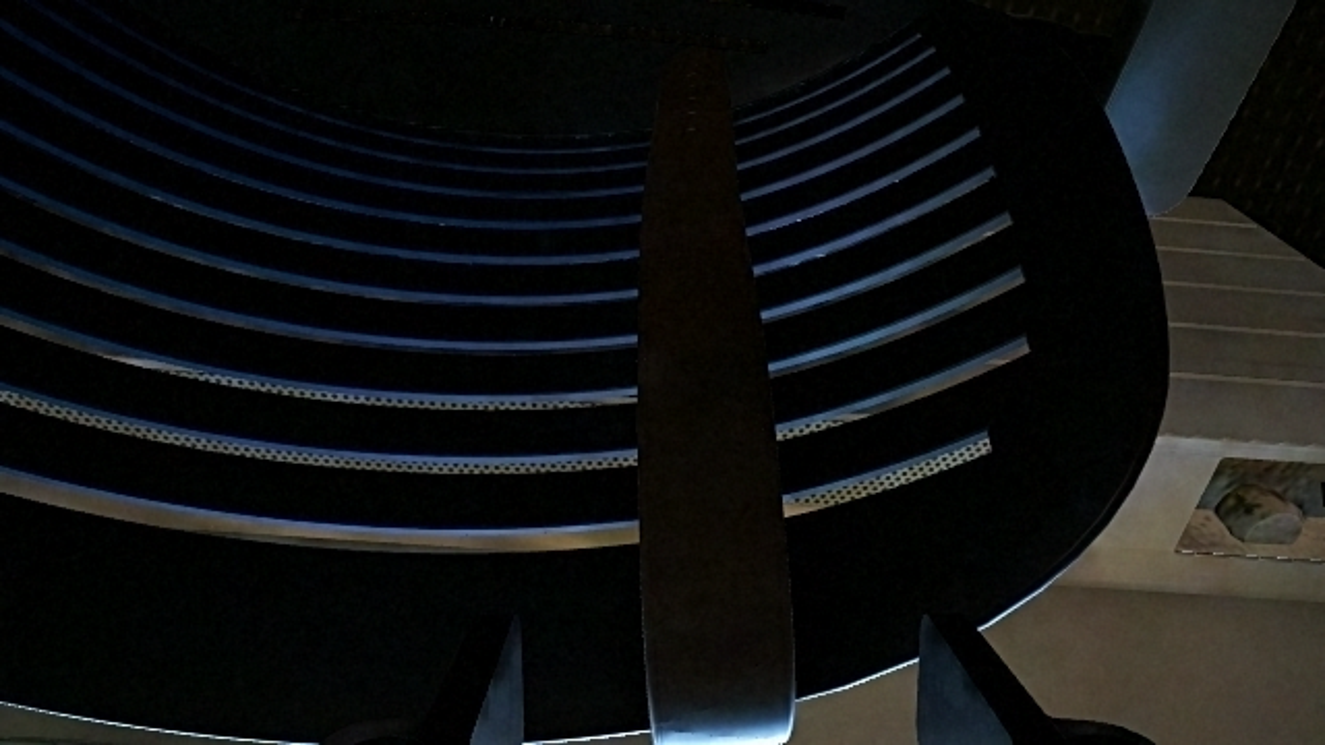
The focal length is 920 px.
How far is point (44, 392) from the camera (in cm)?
27.8
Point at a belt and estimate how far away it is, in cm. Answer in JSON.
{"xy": [702, 253], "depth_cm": 30.6}
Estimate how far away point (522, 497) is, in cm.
28.3
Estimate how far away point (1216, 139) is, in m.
0.344
